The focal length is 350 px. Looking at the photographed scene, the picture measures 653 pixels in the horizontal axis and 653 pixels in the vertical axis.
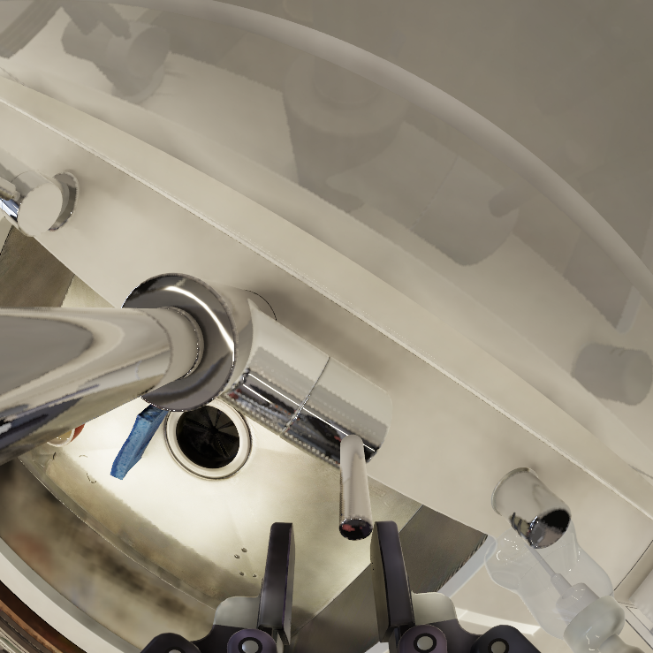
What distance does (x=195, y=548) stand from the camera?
16.30 inches

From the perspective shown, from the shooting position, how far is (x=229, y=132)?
0.204 feet

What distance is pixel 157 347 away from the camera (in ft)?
0.274

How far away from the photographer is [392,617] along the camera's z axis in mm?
67

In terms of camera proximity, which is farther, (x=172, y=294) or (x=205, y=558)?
(x=205, y=558)

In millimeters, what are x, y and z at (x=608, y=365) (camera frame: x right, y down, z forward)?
(53, 7, 50)

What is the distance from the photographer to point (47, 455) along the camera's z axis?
0.409 m

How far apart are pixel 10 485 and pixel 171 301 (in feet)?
1.856

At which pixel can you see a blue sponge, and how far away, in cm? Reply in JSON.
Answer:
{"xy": [127, 451], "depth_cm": 34.3}

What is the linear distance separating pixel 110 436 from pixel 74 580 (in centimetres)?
23.1

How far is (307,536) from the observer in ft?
1.347

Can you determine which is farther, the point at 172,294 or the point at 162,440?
the point at 162,440

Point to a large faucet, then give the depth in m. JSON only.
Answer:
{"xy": [66, 390], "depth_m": 0.046}

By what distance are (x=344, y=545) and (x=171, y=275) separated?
43.5 cm

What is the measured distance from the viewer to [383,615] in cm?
7.2

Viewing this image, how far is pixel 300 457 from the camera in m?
0.409

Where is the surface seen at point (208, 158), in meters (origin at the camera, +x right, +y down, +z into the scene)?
(-0.036, -0.051, 0.094)

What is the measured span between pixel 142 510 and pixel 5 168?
1.520ft

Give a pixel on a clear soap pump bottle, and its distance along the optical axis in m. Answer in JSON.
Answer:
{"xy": [539, 583], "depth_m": 0.166}

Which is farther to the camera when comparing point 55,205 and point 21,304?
point 21,304
